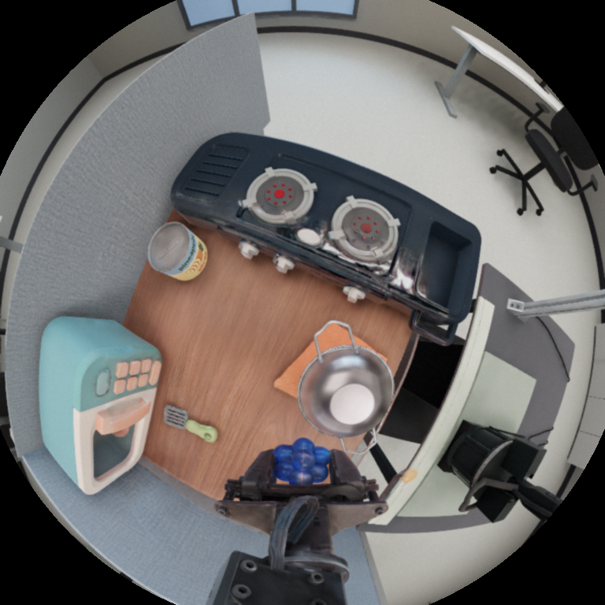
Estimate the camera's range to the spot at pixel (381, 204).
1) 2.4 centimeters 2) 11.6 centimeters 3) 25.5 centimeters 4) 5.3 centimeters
3
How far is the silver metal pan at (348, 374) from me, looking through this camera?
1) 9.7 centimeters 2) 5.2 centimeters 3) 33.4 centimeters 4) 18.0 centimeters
4
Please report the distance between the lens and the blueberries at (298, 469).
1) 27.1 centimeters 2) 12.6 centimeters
2
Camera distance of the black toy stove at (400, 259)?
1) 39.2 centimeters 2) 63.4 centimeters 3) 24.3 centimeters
3
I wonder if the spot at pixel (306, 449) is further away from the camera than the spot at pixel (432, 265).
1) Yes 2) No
2
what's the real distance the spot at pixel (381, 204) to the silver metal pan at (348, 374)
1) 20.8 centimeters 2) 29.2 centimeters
1
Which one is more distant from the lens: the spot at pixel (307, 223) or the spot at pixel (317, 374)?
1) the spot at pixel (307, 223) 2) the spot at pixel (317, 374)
1
